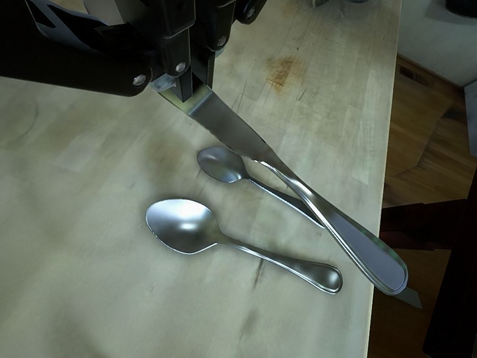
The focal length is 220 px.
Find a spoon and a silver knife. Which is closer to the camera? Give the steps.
Spoon: pixel (223, 165), depth ≈ 21.4 cm
Silver knife: pixel (349, 239), depth ≈ 12.6 cm
Compare the depths: 12.6 < 21.4
Answer: silver knife
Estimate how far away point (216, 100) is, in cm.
12.3
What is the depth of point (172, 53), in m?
0.078
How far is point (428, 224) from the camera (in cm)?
45.7
